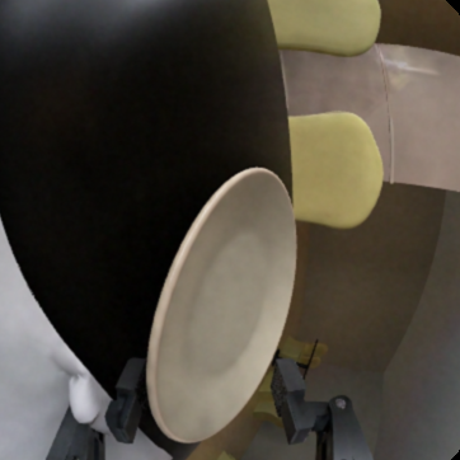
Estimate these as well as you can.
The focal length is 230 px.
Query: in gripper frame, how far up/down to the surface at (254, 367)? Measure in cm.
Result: 7.0 cm down
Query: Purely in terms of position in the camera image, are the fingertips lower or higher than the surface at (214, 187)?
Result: Lower
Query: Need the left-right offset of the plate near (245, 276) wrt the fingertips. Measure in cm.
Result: 2.2 cm to the right
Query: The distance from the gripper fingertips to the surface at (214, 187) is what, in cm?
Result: About 9.4 cm
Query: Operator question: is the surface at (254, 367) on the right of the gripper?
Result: Yes
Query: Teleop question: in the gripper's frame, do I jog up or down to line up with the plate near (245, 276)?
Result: Up
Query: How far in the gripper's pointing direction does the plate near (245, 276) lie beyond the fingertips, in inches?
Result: About 2.8 in
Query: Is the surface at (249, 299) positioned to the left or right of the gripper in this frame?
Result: Right
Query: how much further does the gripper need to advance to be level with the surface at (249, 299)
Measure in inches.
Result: About 3.1 in
